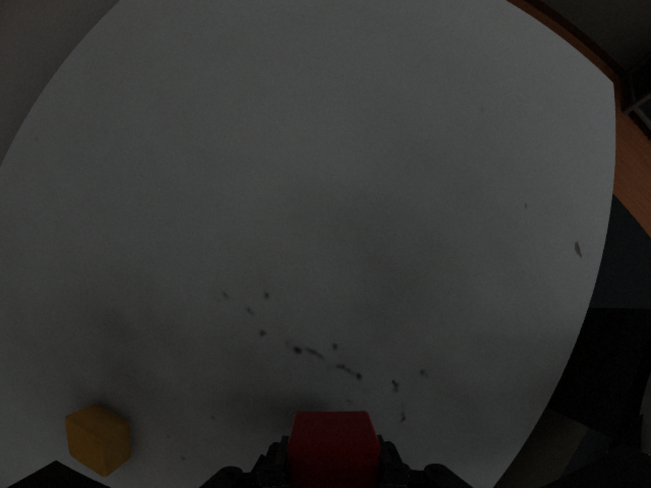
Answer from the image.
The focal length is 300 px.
Input: In this picture, how far from the camera is the yellow block at (99, 443)? Give it in m. Format: JSON
Output: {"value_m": 0.154}
Input: I want to know how far point (437, 212) is from the camera. Give it in m. Format: JSON
Output: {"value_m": 0.227}
Input: Is point (378, 131) in excess of 0.1 metres from the lens? Format: JSON
Output: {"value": true}
